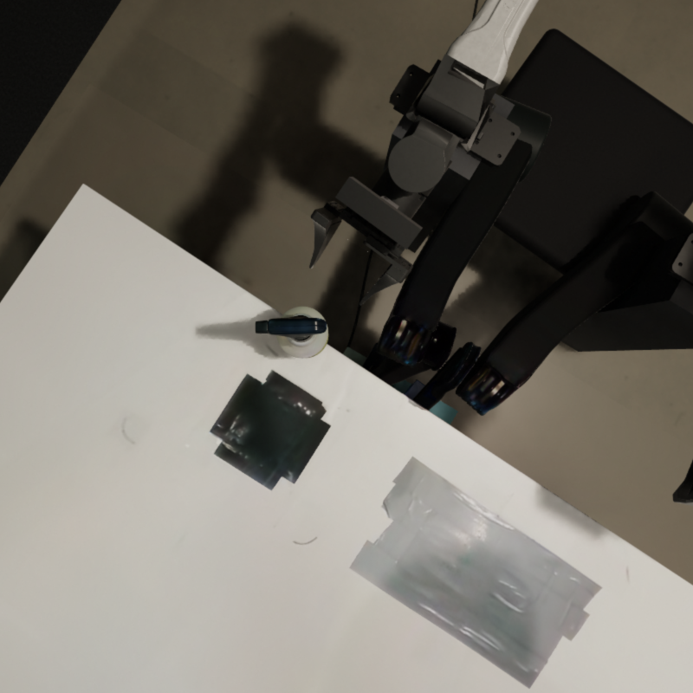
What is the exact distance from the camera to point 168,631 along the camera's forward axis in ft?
3.434

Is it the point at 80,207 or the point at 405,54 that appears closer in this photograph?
the point at 80,207

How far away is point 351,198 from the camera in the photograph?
69.5 cm

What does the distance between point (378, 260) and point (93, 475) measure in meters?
0.992

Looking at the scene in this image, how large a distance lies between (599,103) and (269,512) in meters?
1.011

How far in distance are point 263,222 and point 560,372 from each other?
2.862ft

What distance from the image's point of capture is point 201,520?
1050 mm

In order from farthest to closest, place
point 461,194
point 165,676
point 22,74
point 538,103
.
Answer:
point 22,74 → point 538,103 → point 461,194 → point 165,676

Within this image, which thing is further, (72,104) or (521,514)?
(72,104)

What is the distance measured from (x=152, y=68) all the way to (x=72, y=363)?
3.571 ft

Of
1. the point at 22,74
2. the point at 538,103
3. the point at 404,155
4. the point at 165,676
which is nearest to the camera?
the point at 404,155

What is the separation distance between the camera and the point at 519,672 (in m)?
1.053

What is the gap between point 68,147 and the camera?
5.937 ft

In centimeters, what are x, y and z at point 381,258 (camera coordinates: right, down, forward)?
(9.2, -23.2, 181.7)

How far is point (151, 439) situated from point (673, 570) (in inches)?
56.67

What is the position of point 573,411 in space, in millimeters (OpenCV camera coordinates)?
(594, 167, 1818)

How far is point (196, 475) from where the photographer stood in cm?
105.1

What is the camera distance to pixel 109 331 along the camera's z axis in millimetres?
1052

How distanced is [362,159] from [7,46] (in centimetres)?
98.8

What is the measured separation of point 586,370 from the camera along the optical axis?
1.820 m

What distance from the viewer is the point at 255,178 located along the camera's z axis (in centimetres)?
181.6

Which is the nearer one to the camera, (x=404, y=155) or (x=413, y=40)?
(x=404, y=155)

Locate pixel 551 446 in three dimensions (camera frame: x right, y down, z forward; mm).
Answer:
(533, 259, 1816)
